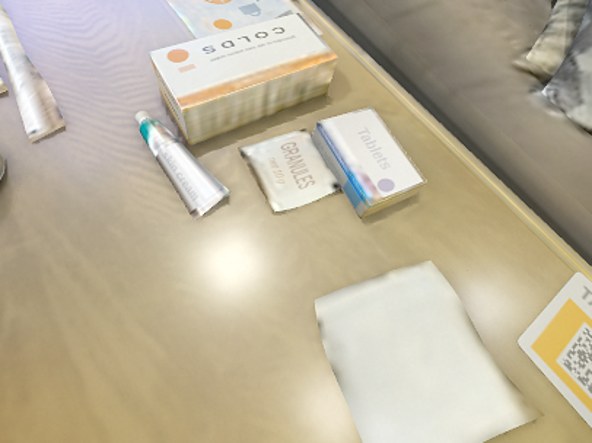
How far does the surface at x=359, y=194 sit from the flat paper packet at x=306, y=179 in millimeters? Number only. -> 51
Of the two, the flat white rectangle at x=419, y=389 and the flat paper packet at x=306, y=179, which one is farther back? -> flat paper packet
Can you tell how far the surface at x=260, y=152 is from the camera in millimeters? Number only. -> 317
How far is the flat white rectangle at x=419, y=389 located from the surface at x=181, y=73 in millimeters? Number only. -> 312
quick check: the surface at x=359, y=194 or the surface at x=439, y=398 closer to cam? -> surface at x=439, y=398
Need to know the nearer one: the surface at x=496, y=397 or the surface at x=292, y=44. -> surface at x=496, y=397
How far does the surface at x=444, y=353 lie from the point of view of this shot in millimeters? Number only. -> 264
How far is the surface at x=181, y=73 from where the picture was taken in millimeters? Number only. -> 285
